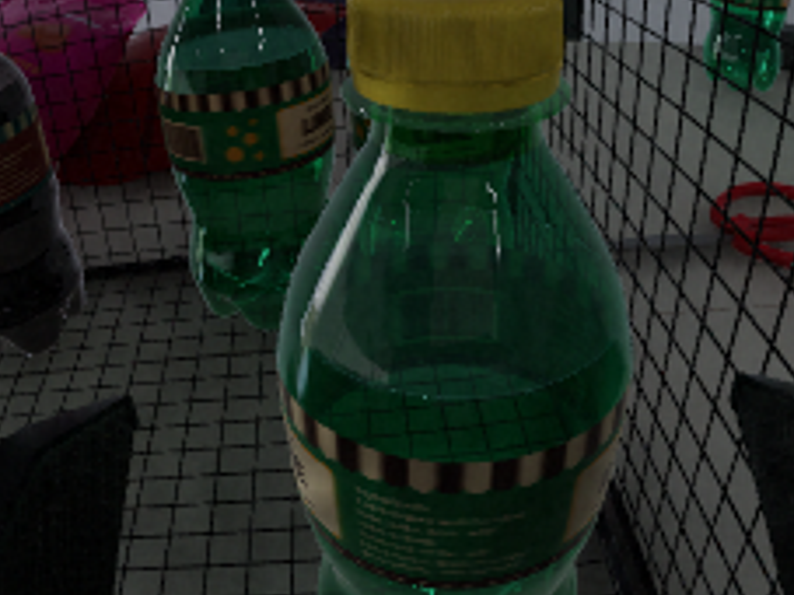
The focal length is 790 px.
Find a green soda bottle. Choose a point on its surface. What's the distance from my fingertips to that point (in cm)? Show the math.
Where the fingertips would meet: pixel (428, 395), depth ≈ 10.6 cm
Green soda bottle: pixel (410, 477), depth ≈ 11.4 cm
Ahead = object depth − fingertip depth = 11.4 − 10.6 = 0.8 cm
Right of the fingertips ≈ -0.2 cm
Down from the fingertips ≈ 1.2 cm
Straight-line distance = √(ahead² + right² + down²) = √(0.8² + (-0.2)² + 1.2²) = 1.5 cm
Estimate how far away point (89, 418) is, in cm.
9.2
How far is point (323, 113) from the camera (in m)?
0.257
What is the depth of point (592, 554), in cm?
21.9
